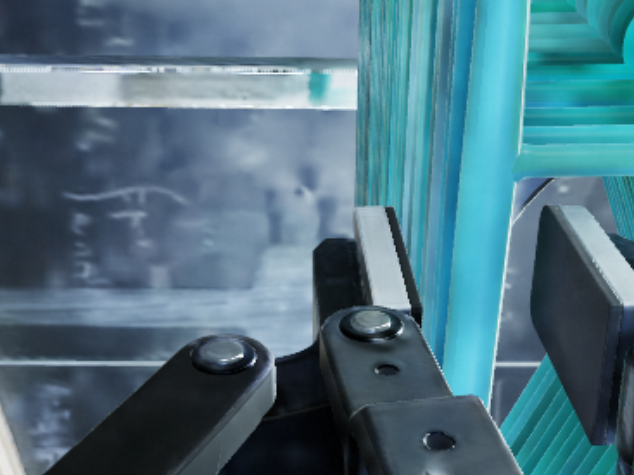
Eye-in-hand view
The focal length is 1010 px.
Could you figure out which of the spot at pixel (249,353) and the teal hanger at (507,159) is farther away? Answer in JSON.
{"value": "teal hanger at (507,159)"}

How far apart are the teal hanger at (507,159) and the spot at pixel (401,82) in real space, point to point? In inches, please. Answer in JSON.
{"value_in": 3.8}

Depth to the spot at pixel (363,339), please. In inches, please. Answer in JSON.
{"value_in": 4.7}

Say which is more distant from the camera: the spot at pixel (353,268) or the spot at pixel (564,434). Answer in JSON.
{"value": "spot at pixel (564,434)"}

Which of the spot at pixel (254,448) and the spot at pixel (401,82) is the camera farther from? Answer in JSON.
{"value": "spot at pixel (401,82)"}

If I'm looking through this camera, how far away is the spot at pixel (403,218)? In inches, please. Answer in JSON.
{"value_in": 9.7}

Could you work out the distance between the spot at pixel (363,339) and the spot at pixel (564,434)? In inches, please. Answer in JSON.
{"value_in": 13.6}

